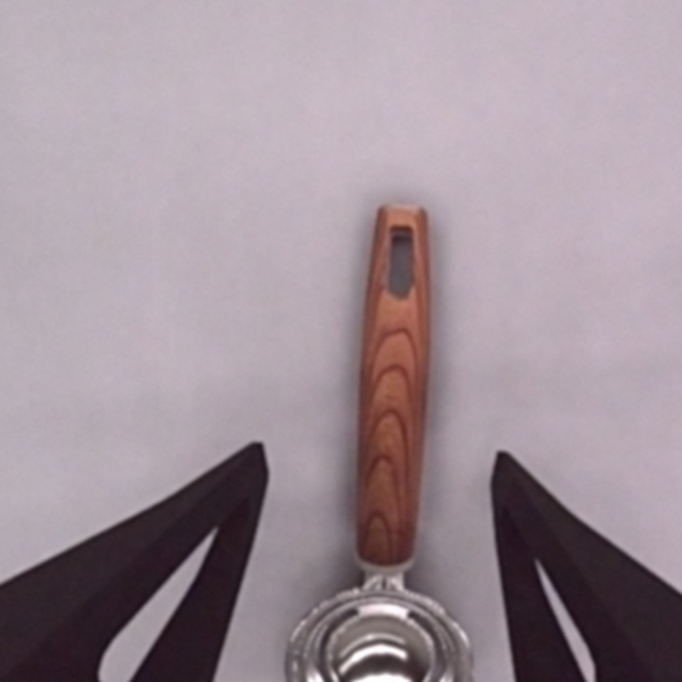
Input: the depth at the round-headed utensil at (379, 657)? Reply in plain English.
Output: The estimated depth of the round-headed utensil at (379, 657) from the camera is 6.1 in.
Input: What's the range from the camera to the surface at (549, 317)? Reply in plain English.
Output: The range from the camera to the surface at (549, 317) is 5.3 in.
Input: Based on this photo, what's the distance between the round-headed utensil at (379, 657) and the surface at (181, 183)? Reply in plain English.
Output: Between the round-headed utensil at (379, 657) and the surface at (181, 183), the distance is 7.6 in.
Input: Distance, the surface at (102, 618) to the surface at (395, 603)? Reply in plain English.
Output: Straight-line distance, the surface at (102, 618) to the surface at (395, 603): 4.7 in.
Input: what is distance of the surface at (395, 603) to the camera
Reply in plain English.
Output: Along the camera's viewing axis, the surface at (395, 603) is 5.7 in out.
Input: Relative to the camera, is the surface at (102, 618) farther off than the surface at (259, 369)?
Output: nope
